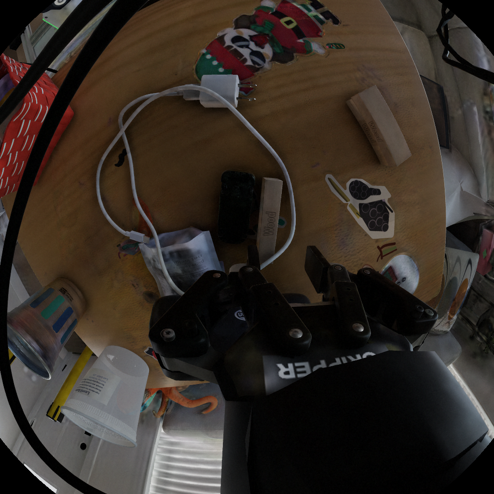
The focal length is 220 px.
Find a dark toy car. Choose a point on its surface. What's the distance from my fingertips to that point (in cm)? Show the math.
Where the fingertips would meet: pixel (280, 255), depth ≈ 17.0 cm
Dark toy car: pixel (242, 193), depth ≈ 17.3 cm
Forward = object depth - fingertip depth = 17.3 - 17.0 = 0.3 cm
Right of the fingertips ≈ -3.1 cm
Down from the fingertips ≈ -5.1 cm
Distance = √(forward² + right² + down²) = √(0.3² + (-3.1)² + (-5.1)²) = 6.0 cm
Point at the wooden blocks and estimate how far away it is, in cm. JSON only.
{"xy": [391, 131], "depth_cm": 14.3}
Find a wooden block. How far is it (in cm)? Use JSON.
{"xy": [269, 224], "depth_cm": 18.0}
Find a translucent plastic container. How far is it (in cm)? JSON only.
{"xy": [116, 374], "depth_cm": 22.6}
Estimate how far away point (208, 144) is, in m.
0.176
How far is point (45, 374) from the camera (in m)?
0.148
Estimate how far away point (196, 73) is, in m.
0.148
